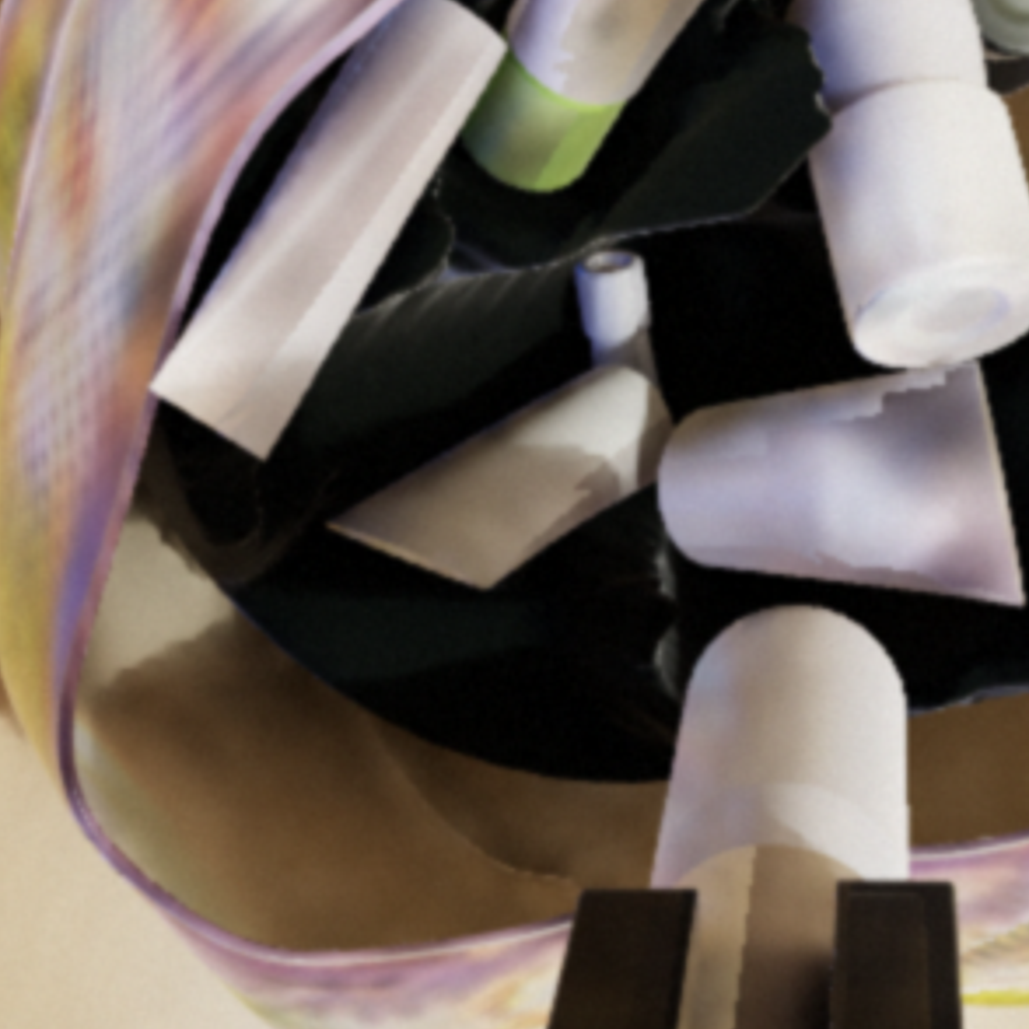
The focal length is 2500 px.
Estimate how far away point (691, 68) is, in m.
0.24
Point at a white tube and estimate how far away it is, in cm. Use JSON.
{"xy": [897, 516], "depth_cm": 26.0}
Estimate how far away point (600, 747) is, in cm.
28.8
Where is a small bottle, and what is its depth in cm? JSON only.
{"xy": [897, 43], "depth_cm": 25.5}
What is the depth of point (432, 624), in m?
0.28
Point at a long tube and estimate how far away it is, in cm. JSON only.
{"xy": [274, 358], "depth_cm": 22.2}
